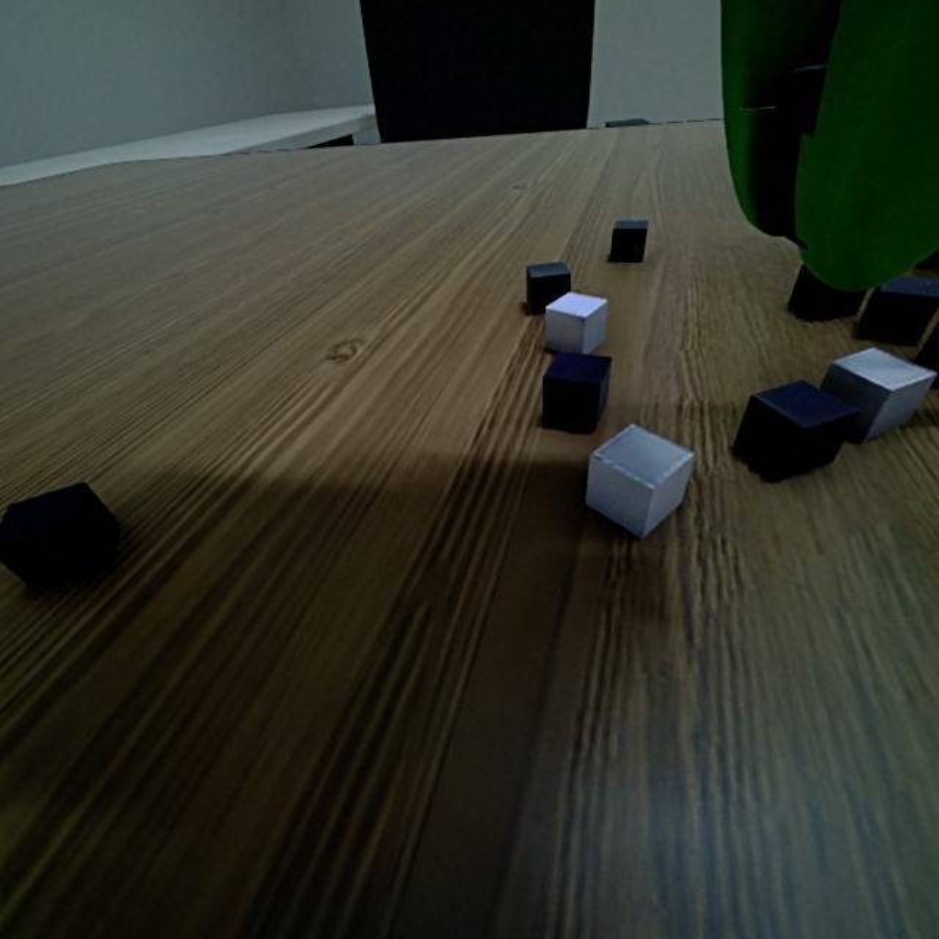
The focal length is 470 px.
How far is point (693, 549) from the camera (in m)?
0.069
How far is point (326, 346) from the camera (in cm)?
13.2
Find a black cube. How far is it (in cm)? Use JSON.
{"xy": [898, 297], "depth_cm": 10.2}
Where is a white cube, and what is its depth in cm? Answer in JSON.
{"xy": [891, 396], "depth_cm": 7.7}
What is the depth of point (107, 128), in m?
1.194
